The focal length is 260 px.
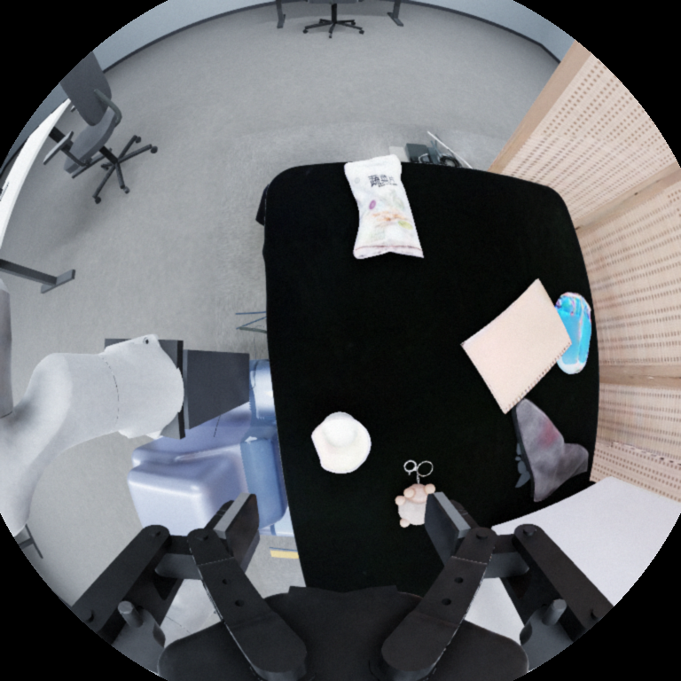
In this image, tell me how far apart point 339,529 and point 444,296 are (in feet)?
1.434

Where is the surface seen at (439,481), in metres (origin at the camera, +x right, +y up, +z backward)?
(0.168, -0.239, -0.382)

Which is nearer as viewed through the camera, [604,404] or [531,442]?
[531,442]

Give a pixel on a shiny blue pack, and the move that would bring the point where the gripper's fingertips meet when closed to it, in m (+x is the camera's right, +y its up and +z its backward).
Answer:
(578, 312), offset (0.484, 0.143, -0.263)

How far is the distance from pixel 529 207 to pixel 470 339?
353mm

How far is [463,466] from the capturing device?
0.384m

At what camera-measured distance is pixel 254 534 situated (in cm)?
9.9

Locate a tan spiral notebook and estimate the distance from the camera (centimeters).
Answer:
[531,354], 38.0 centimeters

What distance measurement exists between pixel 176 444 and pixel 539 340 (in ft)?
2.593

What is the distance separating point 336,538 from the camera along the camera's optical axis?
14.74 inches

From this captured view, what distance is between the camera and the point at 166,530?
0.064 meters

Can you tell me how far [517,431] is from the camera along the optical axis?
38.1 cm

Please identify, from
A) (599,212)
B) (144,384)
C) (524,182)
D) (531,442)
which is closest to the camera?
(144,384)

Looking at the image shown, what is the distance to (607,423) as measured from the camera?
46.0 cm

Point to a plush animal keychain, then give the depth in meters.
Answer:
(410, 503), 0.346 meters

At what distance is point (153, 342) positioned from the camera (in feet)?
1.232

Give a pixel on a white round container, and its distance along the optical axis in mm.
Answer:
(349, 439), 380 mm

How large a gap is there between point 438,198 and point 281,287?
0.329m

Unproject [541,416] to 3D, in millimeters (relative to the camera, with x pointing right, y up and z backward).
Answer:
(365, -138, -368)

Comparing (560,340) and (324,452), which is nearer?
(324,452)

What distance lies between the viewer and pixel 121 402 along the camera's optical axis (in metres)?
0.244

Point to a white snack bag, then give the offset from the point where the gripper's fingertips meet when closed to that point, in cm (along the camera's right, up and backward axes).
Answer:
(379,194), offset (6.4, 32.9, -27.4)
